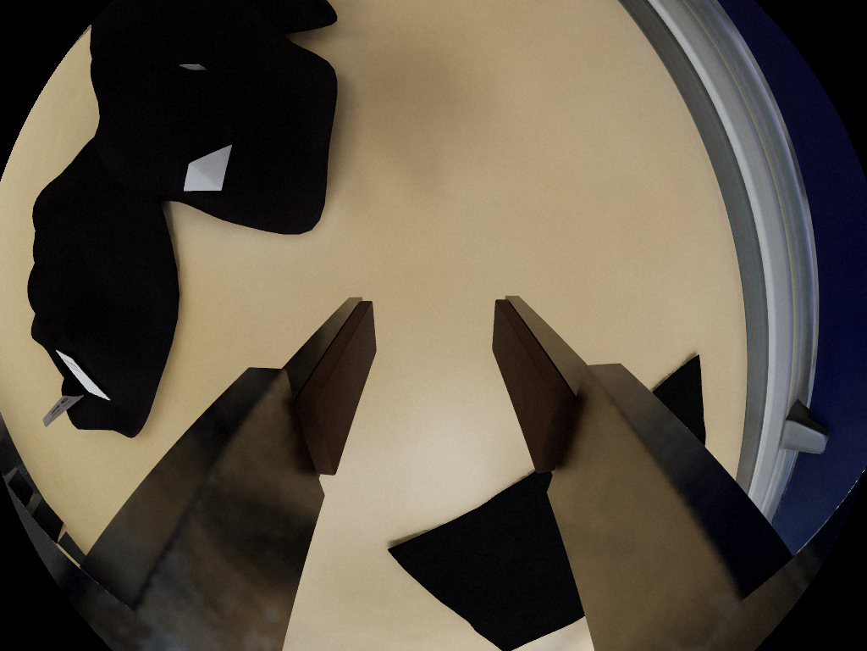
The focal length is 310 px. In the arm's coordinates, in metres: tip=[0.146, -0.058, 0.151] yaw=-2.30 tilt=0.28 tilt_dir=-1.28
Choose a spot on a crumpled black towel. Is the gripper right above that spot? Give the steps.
Crumpled black towel: at (103, 244)
Spot straight below the gripper: (409, 302)
Gap right in the picture ≈ -0.190 m
Gap up in the picture ≈ 0.046 m
Picture right, in the arm's axes = (cos(yaw), sin(yaw)) = (cos(-2.30), sin(-2.30)) = (-0.666, -0.746)
Picture up, in the arm's axes = (-sin(yaw), cos(yaw)) = (0.746, -0.666)
Move = gap right × picture right + gap up × picture up = -0.190 × (-0.666, -0.746) + 0.046 × (0.746, -0.666) = (0.161, 0.111) m
Target = tip + move = (0.146, -0.058) + (0.161, 0.111) = (0.307, 0.053) m
Distance to move = √(0.161² + 0.111²) = 0.196 m
Lined up (within 0.02 m)? 0.196 ≥ 0.02, so no
